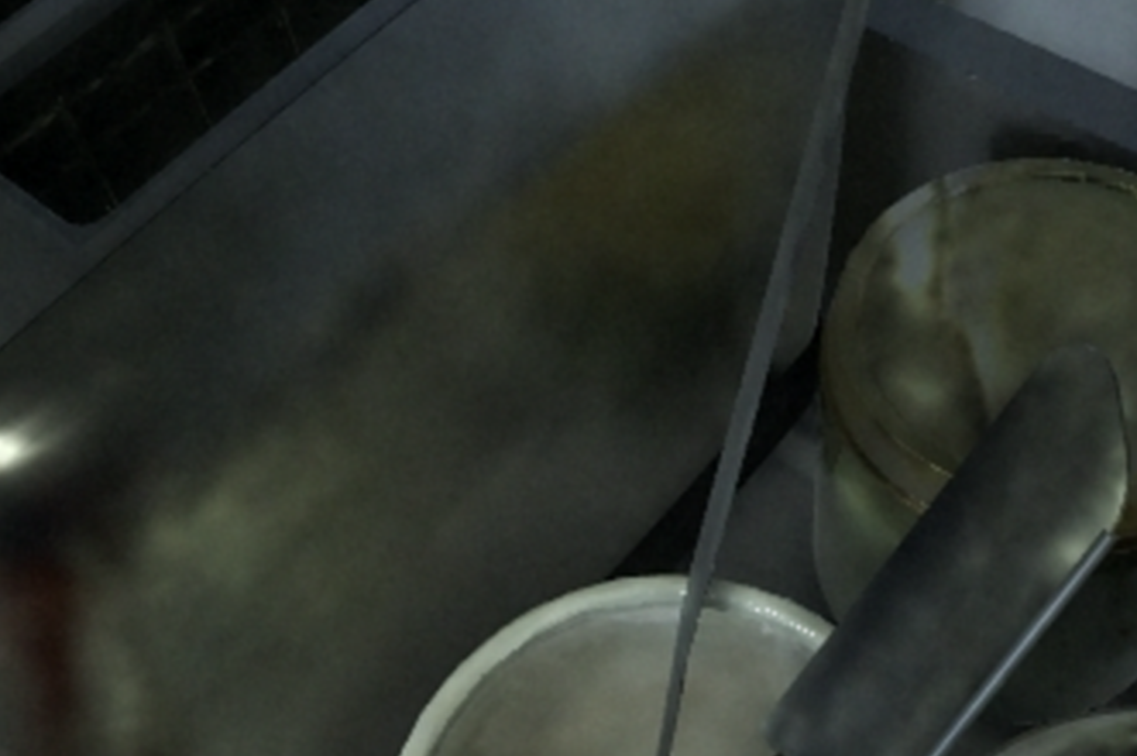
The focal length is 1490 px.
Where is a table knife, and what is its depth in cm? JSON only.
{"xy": [963, 637], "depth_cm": 22.2}
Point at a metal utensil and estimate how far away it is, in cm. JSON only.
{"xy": [702, 561], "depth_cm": 23.6}
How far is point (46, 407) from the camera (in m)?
0.202
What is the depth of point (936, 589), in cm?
22.7
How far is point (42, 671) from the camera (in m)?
0.216
